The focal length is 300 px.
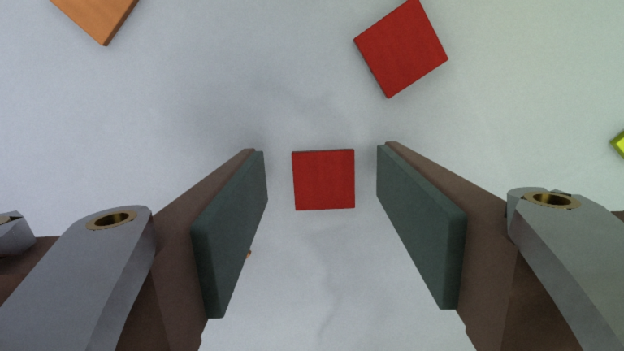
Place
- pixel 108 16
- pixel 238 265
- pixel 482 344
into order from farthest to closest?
pixel 108 16
pixel 238 265
pixel 482 344

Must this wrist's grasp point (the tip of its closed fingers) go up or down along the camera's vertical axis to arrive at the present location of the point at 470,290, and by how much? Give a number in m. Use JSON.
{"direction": "down", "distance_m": 0.020}

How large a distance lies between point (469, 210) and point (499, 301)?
0.01 m

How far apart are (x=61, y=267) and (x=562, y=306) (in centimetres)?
4.7

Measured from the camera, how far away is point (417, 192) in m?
0.07

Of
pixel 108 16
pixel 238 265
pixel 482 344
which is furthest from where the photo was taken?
pixel 108 16

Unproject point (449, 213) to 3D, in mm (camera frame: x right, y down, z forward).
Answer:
(23, 6, 50)

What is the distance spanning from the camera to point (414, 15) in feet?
0.35

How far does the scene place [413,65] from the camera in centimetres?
11.1

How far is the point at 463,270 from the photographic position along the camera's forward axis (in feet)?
0.17

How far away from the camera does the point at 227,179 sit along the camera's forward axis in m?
0.07

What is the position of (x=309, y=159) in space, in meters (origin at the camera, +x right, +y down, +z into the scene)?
(-0.001, -0.007, 0.122)

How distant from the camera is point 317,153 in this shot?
0.12 meters

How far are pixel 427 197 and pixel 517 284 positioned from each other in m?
0.02

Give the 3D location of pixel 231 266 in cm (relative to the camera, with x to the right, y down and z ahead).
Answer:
(-1.7, 1.9, 6.3)

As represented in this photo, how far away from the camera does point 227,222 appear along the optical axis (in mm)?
61

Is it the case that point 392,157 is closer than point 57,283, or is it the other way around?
point 57,283

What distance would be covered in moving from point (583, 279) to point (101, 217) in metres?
0.05

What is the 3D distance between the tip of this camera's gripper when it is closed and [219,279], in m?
0.06

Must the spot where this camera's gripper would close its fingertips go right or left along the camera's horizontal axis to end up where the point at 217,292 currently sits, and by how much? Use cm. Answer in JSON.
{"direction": "left", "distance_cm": 2.0}

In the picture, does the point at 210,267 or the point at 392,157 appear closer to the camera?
the point at 210,267

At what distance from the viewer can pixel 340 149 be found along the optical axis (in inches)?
4.80

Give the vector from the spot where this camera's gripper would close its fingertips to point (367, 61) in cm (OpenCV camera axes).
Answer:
(1.7, -4.2, 0.2)

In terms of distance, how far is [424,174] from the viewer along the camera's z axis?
0.226ft

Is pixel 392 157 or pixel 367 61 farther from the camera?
pixel 367 61

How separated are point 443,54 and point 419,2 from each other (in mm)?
20

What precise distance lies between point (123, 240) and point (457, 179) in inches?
2.37
